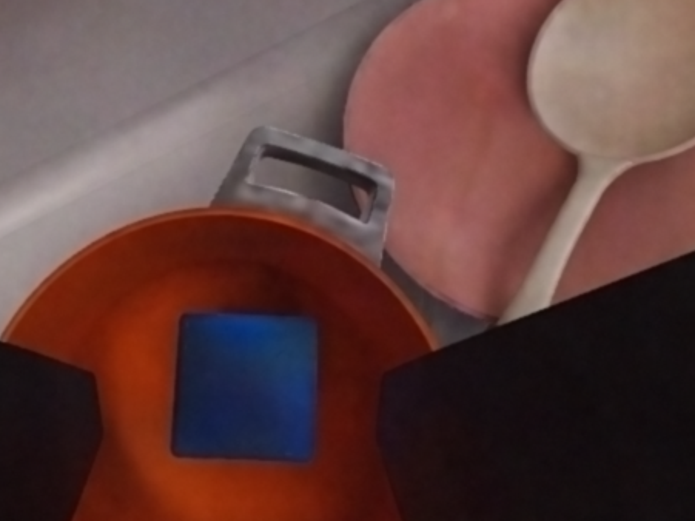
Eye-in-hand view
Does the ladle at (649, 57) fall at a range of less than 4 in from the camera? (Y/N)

N

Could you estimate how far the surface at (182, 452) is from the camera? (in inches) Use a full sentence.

In camera coordinates, the surface at (182, 452) has a depth of 3.7 in.

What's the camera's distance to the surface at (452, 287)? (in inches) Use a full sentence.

The surface at (452, 287) appears at a camera distance of 5.3 in.

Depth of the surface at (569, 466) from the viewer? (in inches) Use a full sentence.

The surface at (569, 466) has a depth from the camera of 1.4 in.

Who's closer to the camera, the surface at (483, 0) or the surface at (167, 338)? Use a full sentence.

Weighing the surface at (483, 0) against the surface at (167, 338) for camera distance, the nearer is the surface at (167, 338).

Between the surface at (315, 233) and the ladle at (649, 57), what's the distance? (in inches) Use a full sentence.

The 3D distance between the surface at (315, 233) and the ladle at (649, 57) comes to 4.3 in.

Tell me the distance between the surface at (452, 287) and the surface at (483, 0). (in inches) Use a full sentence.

Measured point to point, the surface at (452, 287) and the surface at (483, 0) are 3.2 in apart.

